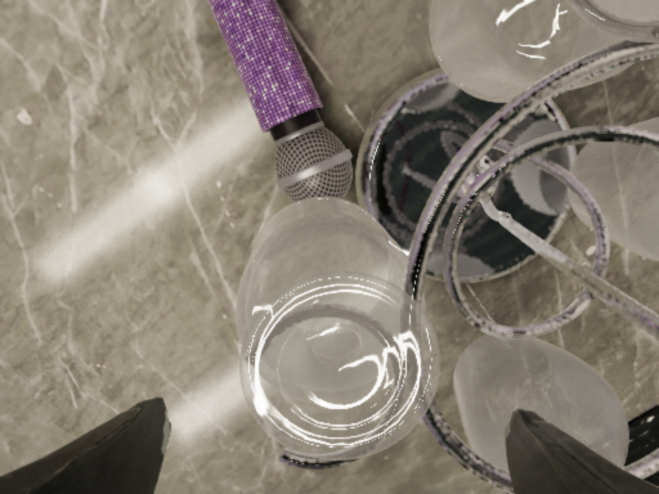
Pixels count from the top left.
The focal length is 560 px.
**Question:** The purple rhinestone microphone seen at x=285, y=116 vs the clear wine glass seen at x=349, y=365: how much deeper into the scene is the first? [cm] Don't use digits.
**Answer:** eighteen centimetres

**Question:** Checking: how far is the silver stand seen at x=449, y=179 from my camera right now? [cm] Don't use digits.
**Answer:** fourteen centimetres

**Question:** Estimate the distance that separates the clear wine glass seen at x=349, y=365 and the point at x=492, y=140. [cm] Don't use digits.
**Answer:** seven centimetres

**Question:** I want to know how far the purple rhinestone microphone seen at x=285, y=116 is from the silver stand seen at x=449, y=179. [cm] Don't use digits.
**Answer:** twenty centimetres

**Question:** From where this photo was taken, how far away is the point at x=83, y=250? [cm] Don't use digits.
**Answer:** thirty-nine centimetres

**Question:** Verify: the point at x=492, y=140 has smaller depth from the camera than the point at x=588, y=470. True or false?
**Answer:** false

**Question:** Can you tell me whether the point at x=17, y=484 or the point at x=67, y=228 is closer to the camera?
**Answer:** the point at x=17, y=484

